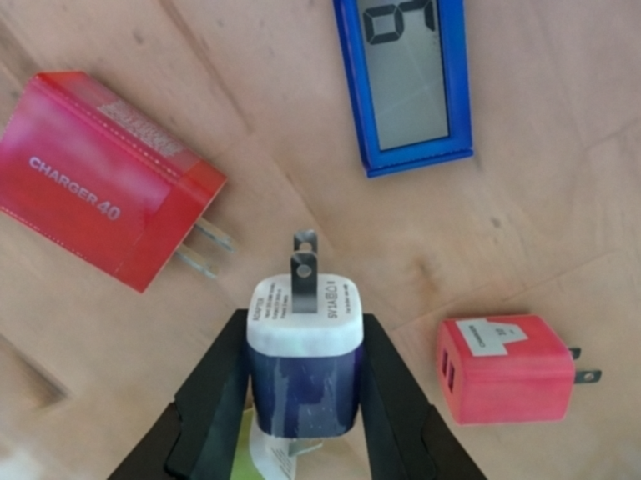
(1) What's the distance to the pink red adapter @ (492, 369) from the camera position? Answer in centimeters. A rough figure will do. Format: JSON
Solution: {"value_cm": 14}
(2) How far from the camera would you say the blue digital timer @ (386, 52) is? Answer in centimeters. A rough figure will do. Format: JSON
Solution: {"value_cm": 11}
(3) Depth estimate for the point at (237, 97), please. Answer in centimeters. A rough figure will do. Format: JSON
Solution: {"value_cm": 13}
(4) Of the two, the point at (637, 187) and the point at (540, 447), which is closest to the camera? Format: JSON
Solution: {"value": "point at (637, 187)"}
(5) Could you estimate how far the point at (378, 298) is from the camera? Answer in centimeters. A rough figure will do. Format: JSON
Solution: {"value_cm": 16}
(6) Which is at less depth: the point at (385, 402) or the point at (492, 53)? Format: JSON
Solution: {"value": "point at (385, 402)"}
